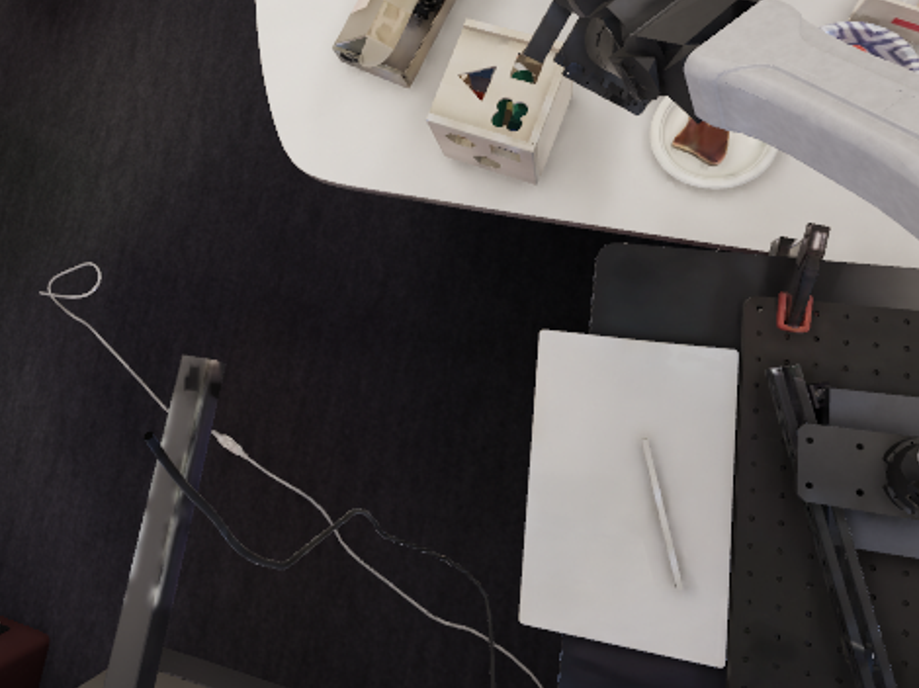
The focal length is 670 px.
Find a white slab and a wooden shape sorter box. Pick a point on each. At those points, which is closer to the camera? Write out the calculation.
White slab: at (597, 448), depth: about 69.0 cm
Wooden shape sorter box: at (480, 40), depth: about 83.1 cm
Comparison: 69.0 < 83.1
Closer to the camera: white slab
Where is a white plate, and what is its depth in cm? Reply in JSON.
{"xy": [663, 124], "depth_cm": 87.1}
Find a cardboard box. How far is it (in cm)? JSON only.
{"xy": [392, 28], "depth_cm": 87.6}
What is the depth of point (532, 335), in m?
1.605
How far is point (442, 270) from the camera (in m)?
1.689
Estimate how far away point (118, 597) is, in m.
1.753
